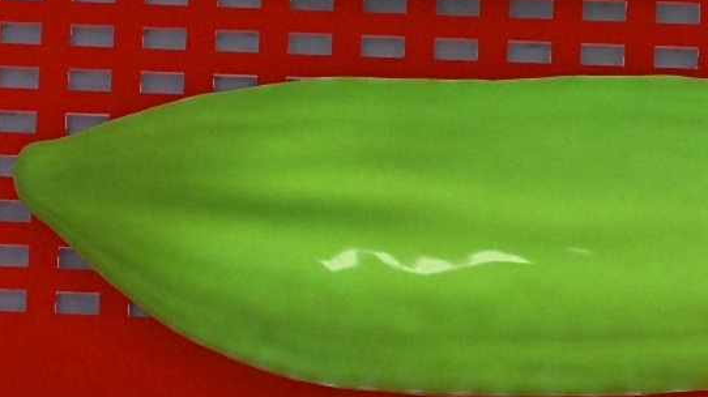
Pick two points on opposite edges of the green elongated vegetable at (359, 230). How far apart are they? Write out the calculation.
True size ~ 4.9 cm
Edge pixels: (359, 77), (359, 390)
Size in pixels = 390 - 77 = 313 px
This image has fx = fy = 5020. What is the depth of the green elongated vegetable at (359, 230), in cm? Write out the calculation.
Distance from the camera = focal length * true size / size in pixels = 5020 * 4.9 / 313 = 78.6 cm
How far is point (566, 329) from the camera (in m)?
0.77
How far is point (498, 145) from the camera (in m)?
0.77
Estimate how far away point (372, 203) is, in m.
0.77
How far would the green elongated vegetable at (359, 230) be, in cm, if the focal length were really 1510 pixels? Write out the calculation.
Distance from the camera = focal length * true size / size in pixels = 1510 * 4.9 / 313 = 23.6 cm
